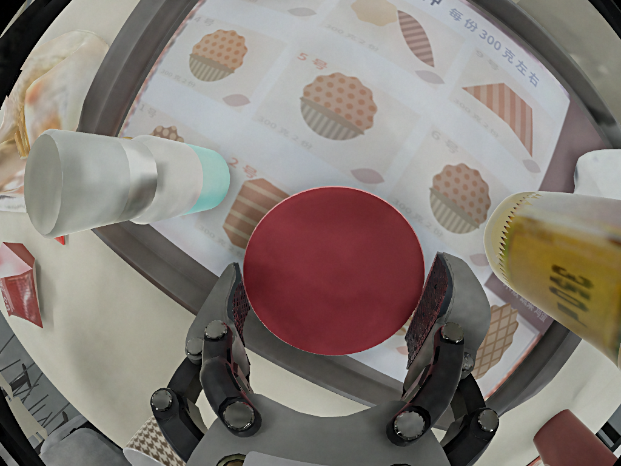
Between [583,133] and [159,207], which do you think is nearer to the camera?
[159,207]

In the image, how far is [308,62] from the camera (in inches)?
5.03

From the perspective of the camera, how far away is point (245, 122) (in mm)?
138

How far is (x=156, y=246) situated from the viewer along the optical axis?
159 mm

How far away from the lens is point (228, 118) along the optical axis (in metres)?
0.14

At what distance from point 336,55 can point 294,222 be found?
0.10 metres

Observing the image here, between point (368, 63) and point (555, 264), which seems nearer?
point (555, 264)

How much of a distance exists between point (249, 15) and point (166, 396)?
20.2cm

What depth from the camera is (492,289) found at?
0.14 m

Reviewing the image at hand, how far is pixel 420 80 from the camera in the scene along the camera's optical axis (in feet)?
0.40

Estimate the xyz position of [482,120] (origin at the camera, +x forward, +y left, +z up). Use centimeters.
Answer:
(12.3, -10.2, 6.6)

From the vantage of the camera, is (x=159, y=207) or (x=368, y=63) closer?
(x=159, y=207)

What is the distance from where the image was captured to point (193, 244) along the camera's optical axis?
154 mm

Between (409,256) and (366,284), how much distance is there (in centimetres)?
2.5

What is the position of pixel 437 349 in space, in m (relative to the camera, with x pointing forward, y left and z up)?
(0.068, -0.038, -0.035)

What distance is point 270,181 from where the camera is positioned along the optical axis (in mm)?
142

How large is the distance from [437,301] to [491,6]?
0.654 ft
